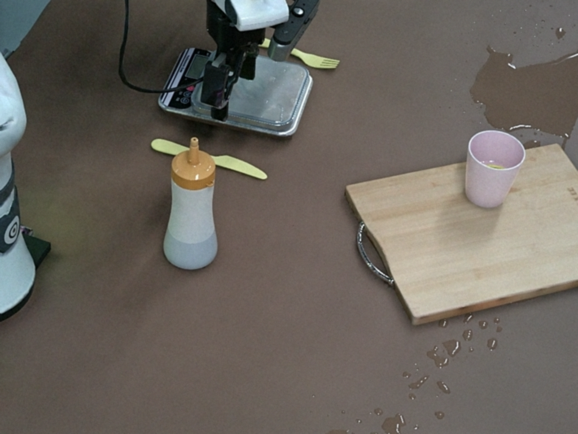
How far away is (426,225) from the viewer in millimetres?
1694

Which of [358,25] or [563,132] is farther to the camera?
[358,25]

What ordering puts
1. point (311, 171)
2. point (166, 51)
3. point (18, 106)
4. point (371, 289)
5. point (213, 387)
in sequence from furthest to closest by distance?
1. point (166, 51)
2. point (311, 171)
3. point (371, 289)
4. point (213, 387)
5. point (18, 106)

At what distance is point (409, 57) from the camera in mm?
1962

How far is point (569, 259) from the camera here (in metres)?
1.67

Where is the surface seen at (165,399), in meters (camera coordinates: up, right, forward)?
(-0.213, -0.145, 1.489)

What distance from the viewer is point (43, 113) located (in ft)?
5.94

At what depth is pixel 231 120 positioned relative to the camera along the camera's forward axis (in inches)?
70.88

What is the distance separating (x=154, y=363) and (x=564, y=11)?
968mm

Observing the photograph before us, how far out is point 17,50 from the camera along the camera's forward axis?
6.233ft

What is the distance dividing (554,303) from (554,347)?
0.07m

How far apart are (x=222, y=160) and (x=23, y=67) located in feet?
1.14

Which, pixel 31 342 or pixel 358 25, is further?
pixel 358 25

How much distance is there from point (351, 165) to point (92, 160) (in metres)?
0.36

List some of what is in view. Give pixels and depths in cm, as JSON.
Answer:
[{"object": "yellow knife", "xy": [246, 168], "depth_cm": 175.9}, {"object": "yellow fork", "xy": [317, 61], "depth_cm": 193.2}, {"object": "wooden cutting board", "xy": [417, 250], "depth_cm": 166.2}, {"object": "pink cup", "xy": [492, 148], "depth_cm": 172.6}, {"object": "sauce bottle", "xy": [201, 241], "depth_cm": 160.0}]

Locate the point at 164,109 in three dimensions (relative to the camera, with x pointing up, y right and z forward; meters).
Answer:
(0.152, -0.177, 1.811)

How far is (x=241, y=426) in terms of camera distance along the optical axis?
4.828 feet

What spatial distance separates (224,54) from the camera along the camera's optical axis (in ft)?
5.19
